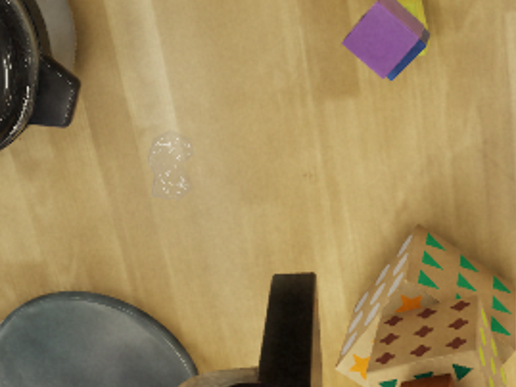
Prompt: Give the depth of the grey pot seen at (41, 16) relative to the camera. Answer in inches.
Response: Roughly 19.2 in.

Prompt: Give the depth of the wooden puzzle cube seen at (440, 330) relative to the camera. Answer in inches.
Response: Roughly 18.3 in.

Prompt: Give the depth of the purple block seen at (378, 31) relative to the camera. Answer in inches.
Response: Roughly 17.0 in.

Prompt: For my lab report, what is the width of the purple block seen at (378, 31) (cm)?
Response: I'd estimate 3.3 cm.

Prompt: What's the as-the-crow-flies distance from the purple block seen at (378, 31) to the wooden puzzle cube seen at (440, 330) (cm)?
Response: approx 14.5 cm

